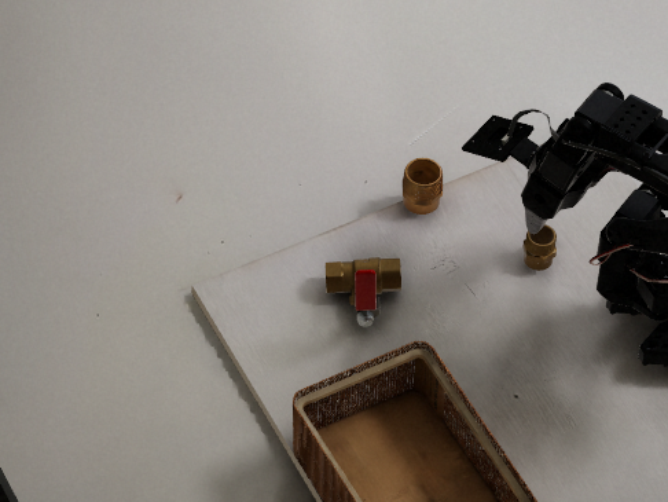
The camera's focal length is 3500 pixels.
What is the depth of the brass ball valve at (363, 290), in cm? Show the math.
Real span ≈ 5.7 cm
Opposite edges: (362, 258), (365, 327)
Span in pixels = sqrt((365 - 362)^2 + (327 - 258)^2) = 69 px
Depth = focal length * real span / span in pixels = 3500 * 5.7 / 69 = 289.1 cm
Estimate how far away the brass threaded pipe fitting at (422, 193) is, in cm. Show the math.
Real span ≈ 4.7 cm
Opposite edges: (422, 158), (422, 214)
Span in pixels = 214 - 158 = 56 px
Depth = focal length * real span / span in pixels = 3500 * 4.7 / 56 = 293.8 cm
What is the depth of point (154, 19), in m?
3.02
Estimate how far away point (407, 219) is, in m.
2.88
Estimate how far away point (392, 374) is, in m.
2.73
